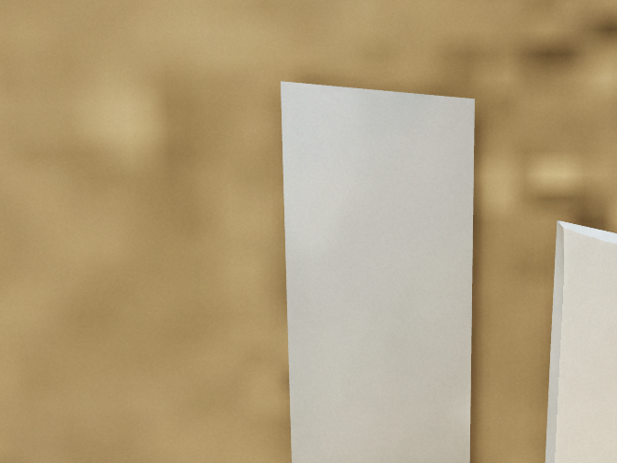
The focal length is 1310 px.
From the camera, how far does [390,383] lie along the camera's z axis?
0.565 ft

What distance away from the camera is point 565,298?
6.63 inches

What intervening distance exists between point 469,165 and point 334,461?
0.044 meters

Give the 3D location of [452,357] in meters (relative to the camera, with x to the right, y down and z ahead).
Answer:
(0.019, 0.016, 0.171)

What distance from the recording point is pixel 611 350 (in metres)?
0.170

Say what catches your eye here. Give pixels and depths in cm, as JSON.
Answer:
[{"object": "long narrow offcut", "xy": [385, 351], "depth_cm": 17.1}]

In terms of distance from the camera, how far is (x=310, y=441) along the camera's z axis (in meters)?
0.174

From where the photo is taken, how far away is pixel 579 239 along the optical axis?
0.547 ft

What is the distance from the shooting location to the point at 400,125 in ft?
0.543

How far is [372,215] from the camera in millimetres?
168

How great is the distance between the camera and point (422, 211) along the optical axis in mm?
167

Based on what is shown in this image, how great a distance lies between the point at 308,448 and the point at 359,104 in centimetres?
4.6

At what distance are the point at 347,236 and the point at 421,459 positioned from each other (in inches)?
1.25

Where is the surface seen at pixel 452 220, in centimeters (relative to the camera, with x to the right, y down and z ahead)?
(1.8, -0.1, 16.7)
